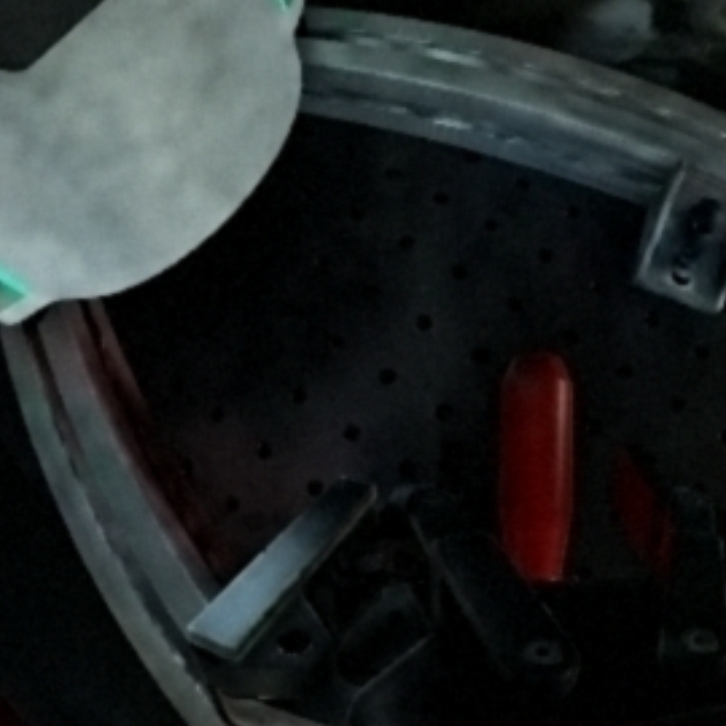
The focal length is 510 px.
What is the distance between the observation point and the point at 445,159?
0.21 metres

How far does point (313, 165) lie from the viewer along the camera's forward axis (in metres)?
0.23

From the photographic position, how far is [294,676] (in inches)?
2.74

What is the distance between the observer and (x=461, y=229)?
0.20 meters

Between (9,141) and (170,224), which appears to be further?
(170,224)

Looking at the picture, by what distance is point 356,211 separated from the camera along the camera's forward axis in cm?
21.5

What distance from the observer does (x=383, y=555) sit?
4.49 inches

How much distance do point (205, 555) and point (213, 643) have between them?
116 mm

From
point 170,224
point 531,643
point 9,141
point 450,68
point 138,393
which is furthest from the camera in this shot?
point 138,393

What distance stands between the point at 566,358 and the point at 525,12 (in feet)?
0.72

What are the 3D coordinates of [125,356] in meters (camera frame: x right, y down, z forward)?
(-0.111, -0.004, 0.220)

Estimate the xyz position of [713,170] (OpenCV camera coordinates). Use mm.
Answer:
(127, -75, 150)

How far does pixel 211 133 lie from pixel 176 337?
10.0 cm

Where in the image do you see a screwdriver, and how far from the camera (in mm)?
(536, 431), 155 mm

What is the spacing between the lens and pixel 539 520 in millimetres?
149

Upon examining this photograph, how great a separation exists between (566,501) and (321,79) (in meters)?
0.20

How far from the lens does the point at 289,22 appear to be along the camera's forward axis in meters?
0.18

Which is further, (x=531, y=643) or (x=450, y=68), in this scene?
(x=450, y=68)
